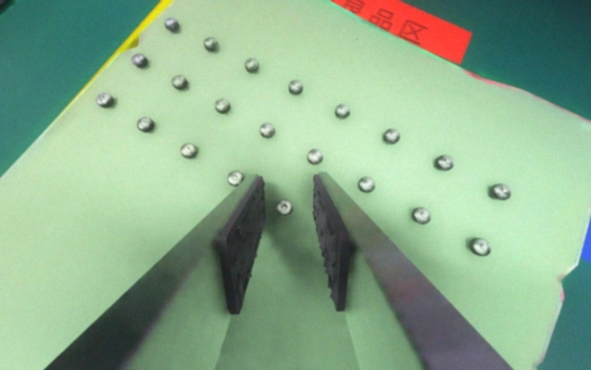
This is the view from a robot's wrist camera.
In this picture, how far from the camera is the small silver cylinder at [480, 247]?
9.5 cm
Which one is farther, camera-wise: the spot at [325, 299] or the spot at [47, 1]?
The spot at [47, 1]
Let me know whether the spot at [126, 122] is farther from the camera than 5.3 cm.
Yes
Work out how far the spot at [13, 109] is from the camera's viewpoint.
12.0 cm
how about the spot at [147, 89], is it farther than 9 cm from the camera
Yes
